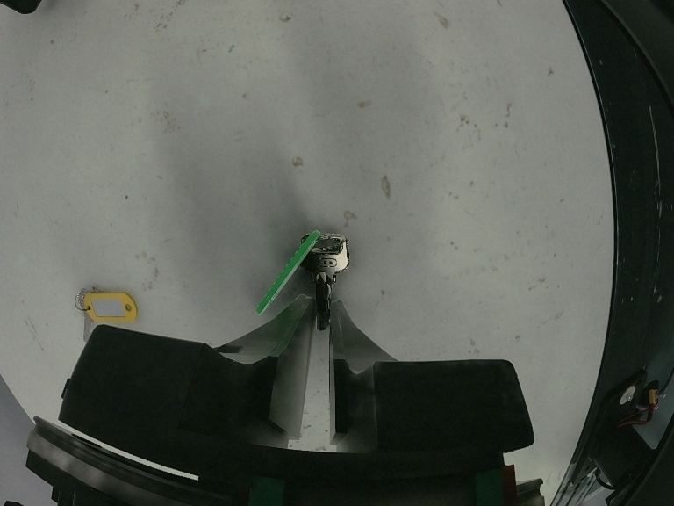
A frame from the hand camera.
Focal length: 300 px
the key at (320, 273) camera range: 14.6 centimetres
camera range to the point at (137, 285): 16.2 centimetres
spatial distance the point at (352, 1) to the key at (320, 273): 14.2 centimetres
camera depth of the point at (417, 82): 13.0 centimetres
range to the point at (390, 231): 15.2 centimetres
proximity winner the point at (197, 494) vs the point at (249, 130): The point at (197, 494)
lens-to-point at (418, 266) distance: 15.7 centimetres
camera-to-point at (352, 1) distance: 11.7 centimetres
